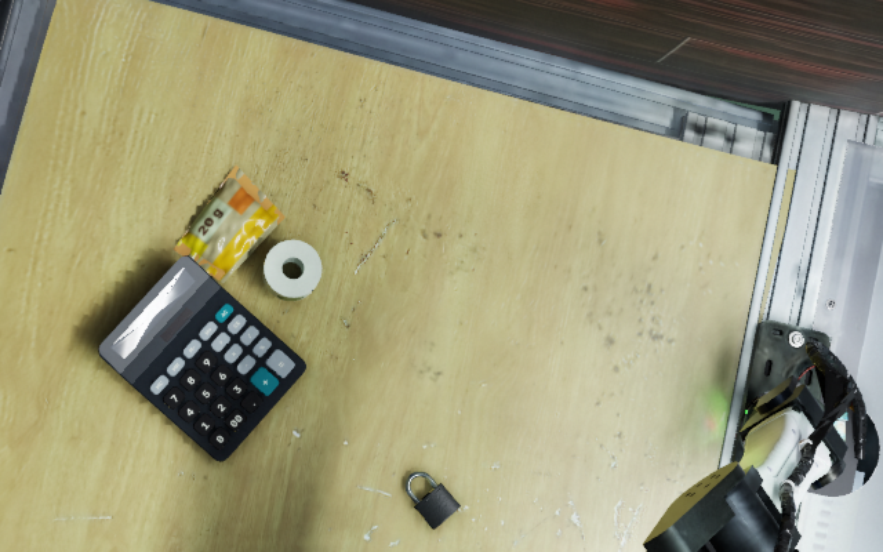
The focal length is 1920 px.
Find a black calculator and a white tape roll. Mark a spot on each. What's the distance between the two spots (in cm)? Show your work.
Black calculator: at (188, 322), depth ≈ 171.6 cm
White tape roll: at (304, 287), depth ≈ 172.2 cm
Gap in the image plane ≈ 10.8 cm
Depth gap = 172.2 − 171.6 = 0.6 cm
Straight-line distance = √(gap in the image plane² + depth gap²) = √(10.8² + 0.6²) = 10.8 cm
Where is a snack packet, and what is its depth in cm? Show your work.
Location: (242, 211)
Edge pixels: (204, 207), (257, 247)
Apparent size = √((257 − 204)² + (247 − 207)²) = 66 px
True size ≈ 6.0 cm
Distance from the camera = focal length × true size / apparent size = 1920 × 6.0 / 66 = 174.5 cm
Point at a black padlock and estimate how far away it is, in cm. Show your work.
Location: (439, 512)
Edge pixels: (410, 474), (447, 518)
Apparent size = √((447 − 410)² + (518 − 474)²) = 57 px
True size ≈ 5.2 cm
Distance from the camera = focal length × true size / apparent size = 1920 × 5.2 / 57 = 175.2 cm
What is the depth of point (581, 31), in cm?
173.3
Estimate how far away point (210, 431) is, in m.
1.711
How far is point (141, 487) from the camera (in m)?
1.707
